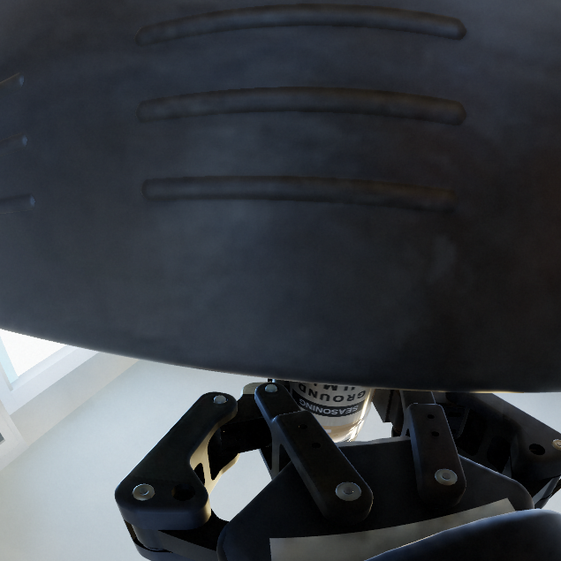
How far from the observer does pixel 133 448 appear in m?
1.670

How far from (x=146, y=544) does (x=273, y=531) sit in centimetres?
3.6

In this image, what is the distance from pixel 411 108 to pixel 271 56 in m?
0.019

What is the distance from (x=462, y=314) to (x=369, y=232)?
2.0cm

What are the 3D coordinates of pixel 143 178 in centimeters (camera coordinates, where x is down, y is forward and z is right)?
(-1.6, 4.7, -2.0)

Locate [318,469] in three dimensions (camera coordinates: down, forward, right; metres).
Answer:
(0.045, 0.072, 0.009)

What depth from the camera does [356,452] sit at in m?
0.086

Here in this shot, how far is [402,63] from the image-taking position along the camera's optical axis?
1.38 inches

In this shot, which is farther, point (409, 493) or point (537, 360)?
point (409, 493)

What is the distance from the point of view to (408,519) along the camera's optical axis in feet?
0.199

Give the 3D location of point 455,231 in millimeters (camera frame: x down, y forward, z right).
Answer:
(-7, 42, 24)

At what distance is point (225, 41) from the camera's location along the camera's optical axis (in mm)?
37

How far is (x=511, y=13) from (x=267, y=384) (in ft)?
0.406

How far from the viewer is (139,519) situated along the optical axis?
0.061 m

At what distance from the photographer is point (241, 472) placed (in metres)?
1.582

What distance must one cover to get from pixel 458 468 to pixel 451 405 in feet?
0.162

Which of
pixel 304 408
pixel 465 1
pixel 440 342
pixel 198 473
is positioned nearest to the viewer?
pixel 465 1

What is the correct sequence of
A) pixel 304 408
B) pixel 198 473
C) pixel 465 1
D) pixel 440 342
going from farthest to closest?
1. pixel 304 408
2. pixel 198 473
3. pixel 440 342
4. pixel 465 1

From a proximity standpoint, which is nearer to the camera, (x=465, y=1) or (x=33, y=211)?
(x=465, y=1)

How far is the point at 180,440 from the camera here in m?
0.088

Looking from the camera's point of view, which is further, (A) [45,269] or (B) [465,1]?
(A) [45,269]

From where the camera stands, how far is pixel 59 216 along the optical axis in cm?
5.2

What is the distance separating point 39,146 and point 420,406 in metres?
0.120
